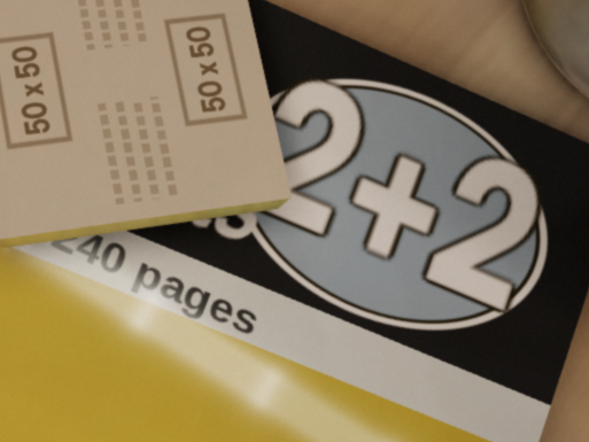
* **the small tan block near (94,83) z distance from camera:** 13.5 cm
* **the spot at pixel (489,269) z distance from camera:** 15.9 cm
* **the spot at pixel (443,237) z distance from camera:** 15.7 cm
* **the spot at pixel (278,66) z distance from camera:** 15.5 cm
* **the spot at pixel (319,218) z distance from camera:** 15.3 cm
* **the spot at pixel (494,319) z distance from camera:** 15.7 cm
* **measured depth of the spot at pixel (126,322):** 14.2 cm
* **the spot at pixel (516,157) depth value:** 16.3 cm
